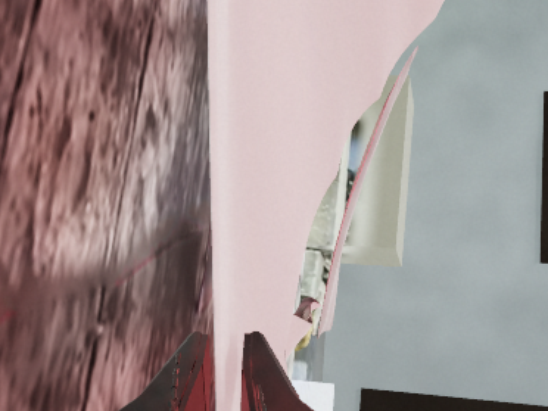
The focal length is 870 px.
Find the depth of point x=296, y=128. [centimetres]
19.0 cm
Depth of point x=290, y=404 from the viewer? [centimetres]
10.8 cm
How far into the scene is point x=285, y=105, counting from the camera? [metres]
0.182 m
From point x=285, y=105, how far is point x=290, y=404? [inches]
3.4 in
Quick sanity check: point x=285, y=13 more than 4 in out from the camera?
yep
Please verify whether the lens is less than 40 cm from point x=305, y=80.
yep
